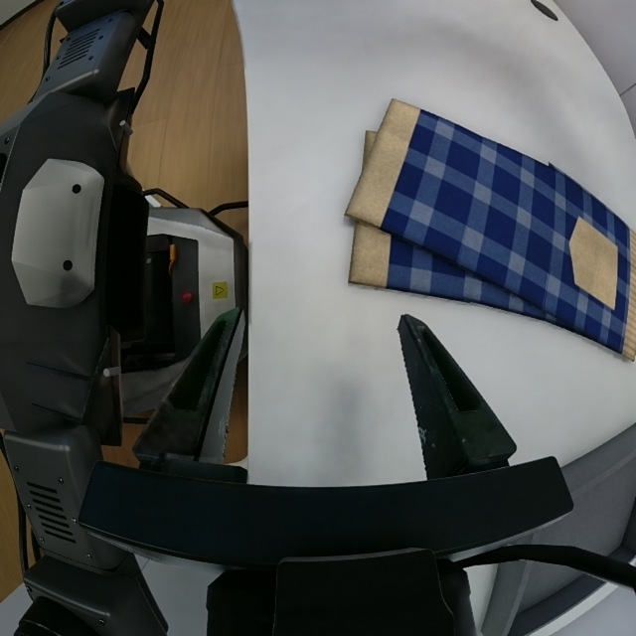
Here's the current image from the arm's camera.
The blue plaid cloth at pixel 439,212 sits 18.9 cm from the camera.
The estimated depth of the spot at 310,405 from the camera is 18.9 cm.
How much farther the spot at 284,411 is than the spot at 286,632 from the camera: 16.5 cm.
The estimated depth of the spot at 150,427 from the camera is 6.9 cm.
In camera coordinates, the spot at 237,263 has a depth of 64.8 cm.
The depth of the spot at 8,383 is 13.5 cm.
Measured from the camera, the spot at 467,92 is 20.7 cm away.
